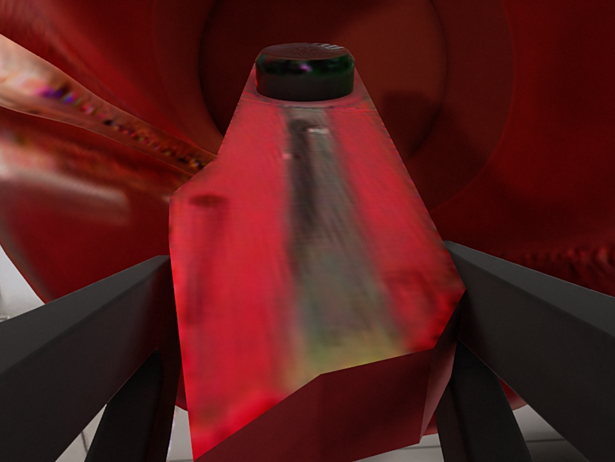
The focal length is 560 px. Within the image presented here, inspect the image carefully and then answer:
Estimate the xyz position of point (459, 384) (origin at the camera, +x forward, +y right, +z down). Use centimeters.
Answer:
(6.9, 1.9, 1.9)

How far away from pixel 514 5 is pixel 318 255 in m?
0.188

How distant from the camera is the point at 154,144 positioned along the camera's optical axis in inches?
6.80

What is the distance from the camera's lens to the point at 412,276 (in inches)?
2.55

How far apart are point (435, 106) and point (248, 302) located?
0.275 m

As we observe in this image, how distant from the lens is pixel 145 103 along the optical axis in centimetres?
20.6

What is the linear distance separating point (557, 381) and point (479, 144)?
228 mm

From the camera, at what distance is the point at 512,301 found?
0.167 feet

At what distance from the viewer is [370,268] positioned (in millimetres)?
66

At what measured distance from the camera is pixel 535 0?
19.7 centimetres

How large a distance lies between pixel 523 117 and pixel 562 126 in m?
0.031

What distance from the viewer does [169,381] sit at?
76 millimetres

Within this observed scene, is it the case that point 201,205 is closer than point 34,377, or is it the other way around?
point 34,377

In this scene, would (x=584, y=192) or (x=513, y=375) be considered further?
(x=584, y=192)

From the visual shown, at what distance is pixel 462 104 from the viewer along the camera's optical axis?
284mm

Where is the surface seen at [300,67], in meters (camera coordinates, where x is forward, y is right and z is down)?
(0.124, -0.002, -0.036)

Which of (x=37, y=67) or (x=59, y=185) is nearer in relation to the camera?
(x=37, y=67)
